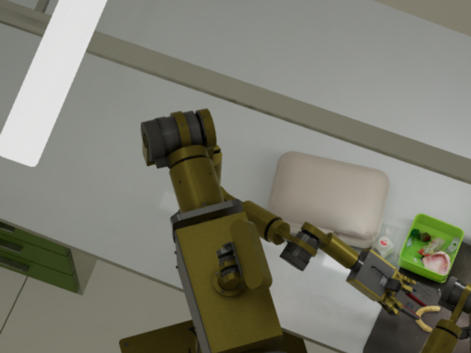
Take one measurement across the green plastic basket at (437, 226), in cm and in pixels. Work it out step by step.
Real size ~ 14.8 cm
Edge pixels: (419, 275), (441, 220)
Size in pixels = sqrt((441 - 419)**2 + (275 - 220)**2) = 59 px
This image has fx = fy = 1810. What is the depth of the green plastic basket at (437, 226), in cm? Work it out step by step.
Distance from the camera = focal length * real size / size in pixels = 1810 * 14.8 / 59 = 454.0 cm
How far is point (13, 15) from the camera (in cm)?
420.0
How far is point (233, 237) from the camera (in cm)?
383.1
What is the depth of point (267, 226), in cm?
435.1
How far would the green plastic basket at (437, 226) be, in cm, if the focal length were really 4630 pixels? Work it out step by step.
Distance from the camera = focal length * real size / size in pixels = 4630 * 14.8 / 59 = 1161.4 cm
